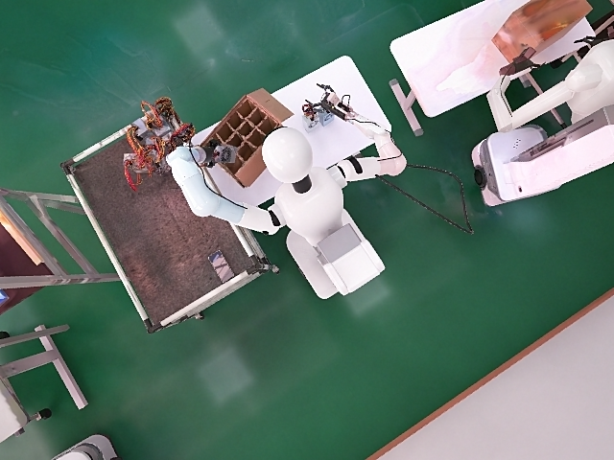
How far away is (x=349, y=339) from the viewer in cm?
265.9

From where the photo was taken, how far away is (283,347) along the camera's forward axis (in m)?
2.67

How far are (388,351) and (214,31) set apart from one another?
291.1 cm

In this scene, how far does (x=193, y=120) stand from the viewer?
2.88 m

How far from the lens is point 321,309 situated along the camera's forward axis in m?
2.69

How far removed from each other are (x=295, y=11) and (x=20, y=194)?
7.907ft

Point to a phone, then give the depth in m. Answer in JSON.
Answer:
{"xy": [221, 266], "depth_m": 1.978}

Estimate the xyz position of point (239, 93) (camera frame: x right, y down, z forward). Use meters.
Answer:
(-0.549, -1.109, 2.888)

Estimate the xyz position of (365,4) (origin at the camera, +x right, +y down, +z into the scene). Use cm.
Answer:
(47.8, -186.0, 293.1)

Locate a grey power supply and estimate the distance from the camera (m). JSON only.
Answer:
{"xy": [159, 113], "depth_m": 1.940}

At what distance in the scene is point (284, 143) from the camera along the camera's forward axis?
123.3 cm

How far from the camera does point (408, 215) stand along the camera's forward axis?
2740mm

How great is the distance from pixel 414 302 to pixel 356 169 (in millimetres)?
1519

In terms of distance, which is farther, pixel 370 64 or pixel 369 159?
pixel 370 64

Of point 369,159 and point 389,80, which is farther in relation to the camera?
point 389,80

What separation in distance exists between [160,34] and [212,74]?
0.57m

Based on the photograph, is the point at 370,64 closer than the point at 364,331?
No

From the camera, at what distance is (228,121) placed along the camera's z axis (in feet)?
6.60

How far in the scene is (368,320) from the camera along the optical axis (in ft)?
8.76
